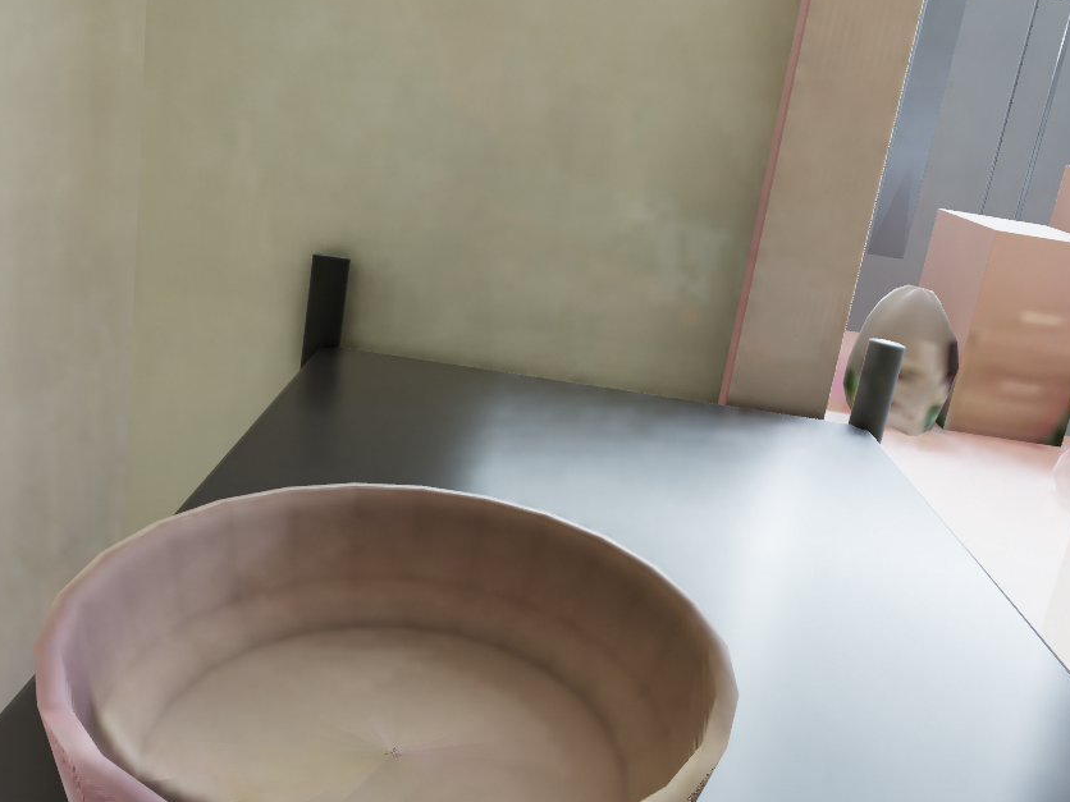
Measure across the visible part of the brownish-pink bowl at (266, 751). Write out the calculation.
Actual span ≈ 15.9 cm
Opposite edges: (57, 769), (736, 703)
Apparent span = √((736 - 57)² + (769 - 703)²) = 682 px
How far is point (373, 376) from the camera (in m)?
0.63
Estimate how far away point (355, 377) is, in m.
0.62
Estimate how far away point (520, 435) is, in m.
0.57
